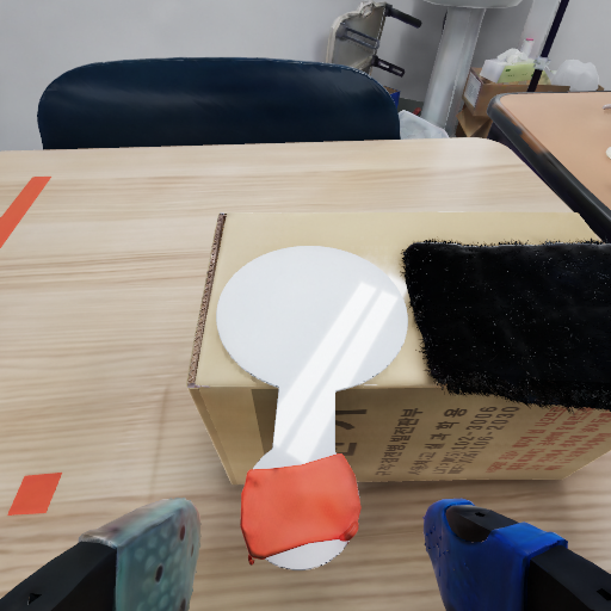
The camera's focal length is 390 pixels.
[INFO] camera-to-white round paddle at pixel (333, 334) distance: 138 mm
[INFO] the black fur cloth at pixel (466, 323) depth from viewpoint: 139 mm
[INFO] the white round paddle at pixel (333, 334) → the black fur cloth at pixel (466, 323) length: 48 mm
